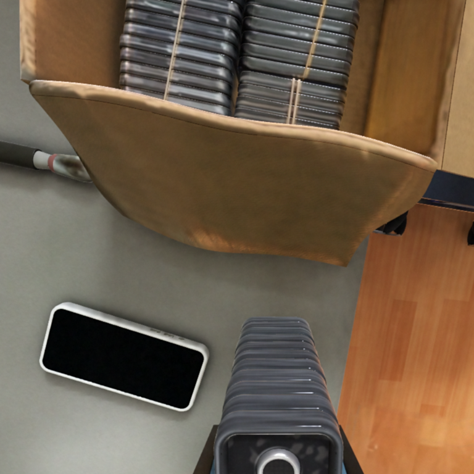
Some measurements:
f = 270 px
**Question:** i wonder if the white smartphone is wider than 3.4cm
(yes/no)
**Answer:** yes

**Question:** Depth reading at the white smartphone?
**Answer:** Roughly 28.5cm from the viewpoint.

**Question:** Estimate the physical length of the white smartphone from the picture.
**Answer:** Approximately 16.9cm.

